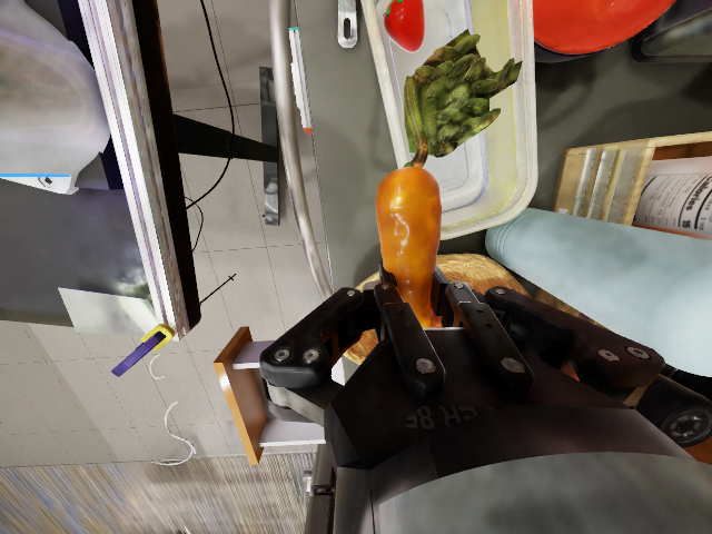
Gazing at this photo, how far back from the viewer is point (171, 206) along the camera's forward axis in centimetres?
30.3

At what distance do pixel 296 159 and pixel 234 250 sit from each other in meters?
1.008

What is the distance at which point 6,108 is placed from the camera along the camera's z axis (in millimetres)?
184

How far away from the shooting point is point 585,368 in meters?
0.079

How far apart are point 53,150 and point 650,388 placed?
60.9 centimetres

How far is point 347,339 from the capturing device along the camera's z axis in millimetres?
121

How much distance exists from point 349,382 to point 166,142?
35.7 centimetres

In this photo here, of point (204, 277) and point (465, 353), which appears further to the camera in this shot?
point (204, 277)

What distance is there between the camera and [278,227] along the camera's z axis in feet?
3.820

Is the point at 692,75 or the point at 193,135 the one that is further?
the point at 193,135

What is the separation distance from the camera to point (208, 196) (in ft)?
3.653

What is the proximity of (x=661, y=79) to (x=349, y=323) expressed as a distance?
407 mm

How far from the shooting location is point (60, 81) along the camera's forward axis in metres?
0.210

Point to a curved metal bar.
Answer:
[283, 7]

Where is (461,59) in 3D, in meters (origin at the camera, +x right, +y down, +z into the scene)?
(0.058, -0.114, 0.131)

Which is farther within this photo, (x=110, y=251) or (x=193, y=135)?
(x=193, y=135)

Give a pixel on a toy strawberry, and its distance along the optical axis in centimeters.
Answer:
(404, 29), 20.9 centimeters

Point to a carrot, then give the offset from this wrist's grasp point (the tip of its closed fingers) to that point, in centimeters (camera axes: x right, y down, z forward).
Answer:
[456, 77], offset (2.3, -11.4, -3.2)

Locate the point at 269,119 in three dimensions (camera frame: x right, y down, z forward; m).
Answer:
(-0.337, -0.576, 0.934)

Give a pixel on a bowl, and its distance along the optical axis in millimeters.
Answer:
[539,55], 212 millimeters

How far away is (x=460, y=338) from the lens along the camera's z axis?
91mm
